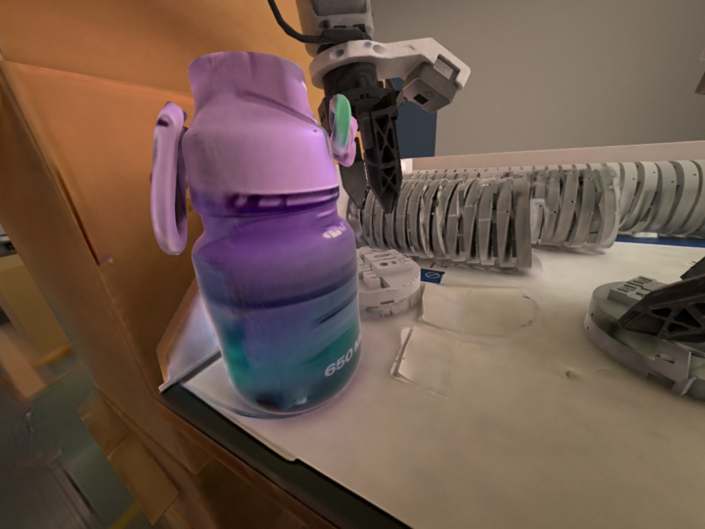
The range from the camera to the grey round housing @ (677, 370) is 142 mm.
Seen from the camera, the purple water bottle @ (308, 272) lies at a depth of 115 mm.
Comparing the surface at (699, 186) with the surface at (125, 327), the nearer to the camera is the surface at (125, 327).
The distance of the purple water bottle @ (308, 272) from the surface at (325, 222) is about 28 mm.
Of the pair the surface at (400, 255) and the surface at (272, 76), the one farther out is the surface at (400, 255).
